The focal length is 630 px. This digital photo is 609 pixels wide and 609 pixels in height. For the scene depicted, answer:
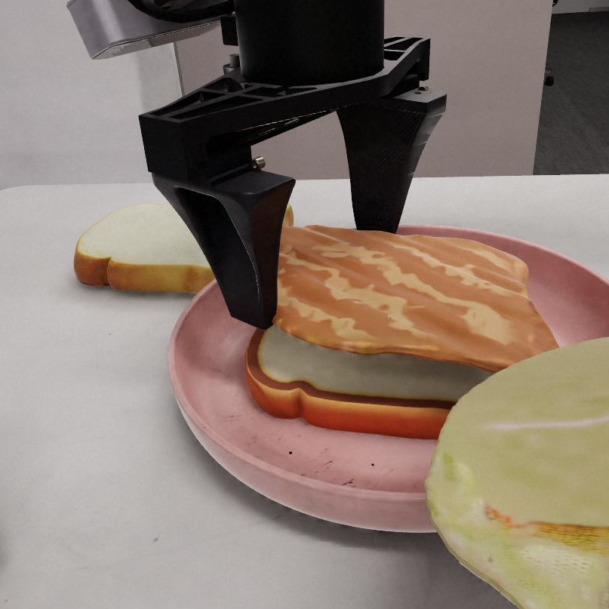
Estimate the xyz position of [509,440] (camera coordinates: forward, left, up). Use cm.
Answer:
(14.4, -4.7, -3.1)

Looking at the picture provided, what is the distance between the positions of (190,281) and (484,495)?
0.288 m

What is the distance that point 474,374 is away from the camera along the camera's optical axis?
0.271m

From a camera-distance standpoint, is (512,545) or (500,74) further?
(500,74)

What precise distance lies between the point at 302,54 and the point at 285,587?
0.185 meters

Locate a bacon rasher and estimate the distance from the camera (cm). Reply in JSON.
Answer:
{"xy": [343, 272], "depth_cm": 29.0}

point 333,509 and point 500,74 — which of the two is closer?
point 333,509

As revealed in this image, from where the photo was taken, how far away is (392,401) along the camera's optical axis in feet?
0.857

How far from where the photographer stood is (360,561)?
8.65 inches

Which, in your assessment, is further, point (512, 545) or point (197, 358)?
point (197, 358)

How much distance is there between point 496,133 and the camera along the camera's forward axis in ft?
4.125

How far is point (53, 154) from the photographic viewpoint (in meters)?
0.599

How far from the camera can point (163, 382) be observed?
31.8cm

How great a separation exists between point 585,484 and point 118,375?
9.99 inches

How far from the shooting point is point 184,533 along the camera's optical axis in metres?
0.236

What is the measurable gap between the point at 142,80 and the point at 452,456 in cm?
50.7

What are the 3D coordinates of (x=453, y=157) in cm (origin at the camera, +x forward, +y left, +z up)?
(128.8, -30.1, 29.7)

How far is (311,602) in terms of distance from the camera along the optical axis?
0.208 m
